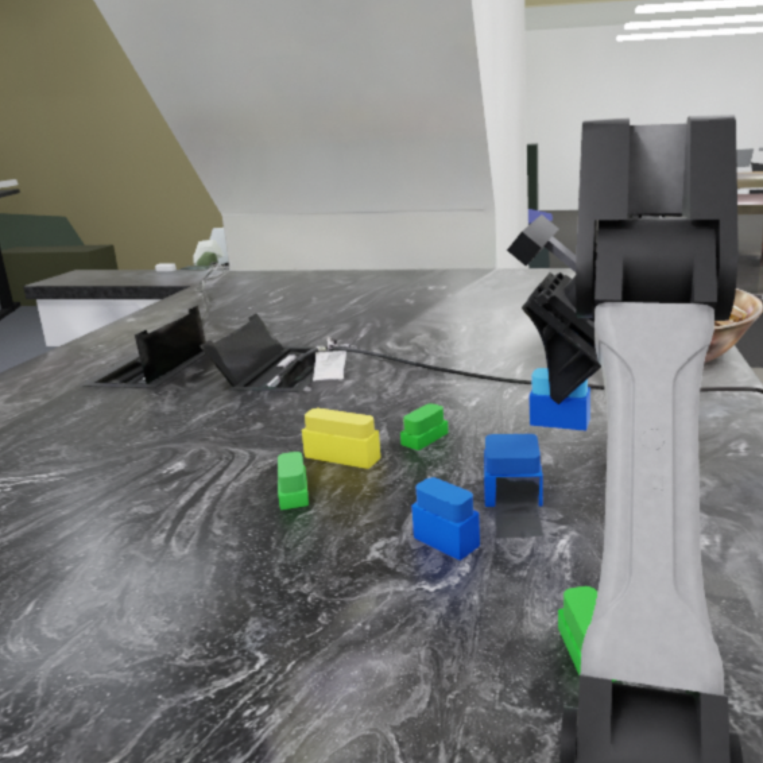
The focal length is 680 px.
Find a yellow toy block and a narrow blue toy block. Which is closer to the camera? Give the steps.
Yellow toy block: pixel (340, 429), depth ~ 83.9 cm
Narrow blue toy block: pixel (437, 512), depth ~ 66.2 cm
Depths: 66.2 < 83.9
Closer: narrow blue toy block
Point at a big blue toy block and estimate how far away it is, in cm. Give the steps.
Location: (506, 461)
Endpoints: (513, 434), (513, 505)
Apparent span = 505 - 434 = 71 px
Actual span ~ 8.0 cm
Distance from the camera = focal length * actual span / apparent span = 680 * 8.0 / 71 = 76.6 cm
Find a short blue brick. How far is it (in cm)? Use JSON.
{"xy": [562, 415], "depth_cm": 74.3}
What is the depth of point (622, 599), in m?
0.330
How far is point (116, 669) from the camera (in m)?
0.538
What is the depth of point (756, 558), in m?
0.641
